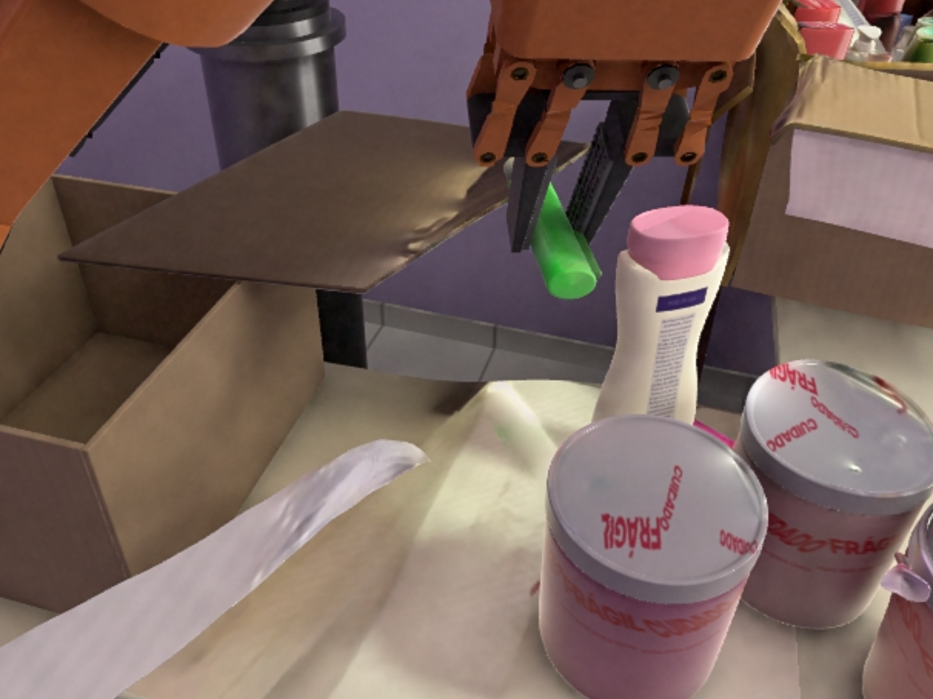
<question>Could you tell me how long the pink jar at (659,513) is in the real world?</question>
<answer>14.1 centimetres</answer>
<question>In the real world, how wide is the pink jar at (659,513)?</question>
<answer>9.1 centimetres</answer>
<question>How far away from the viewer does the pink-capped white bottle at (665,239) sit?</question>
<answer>40.7 centimetres</answer>
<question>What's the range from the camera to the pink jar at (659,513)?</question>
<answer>35.4 centimetres</answer>
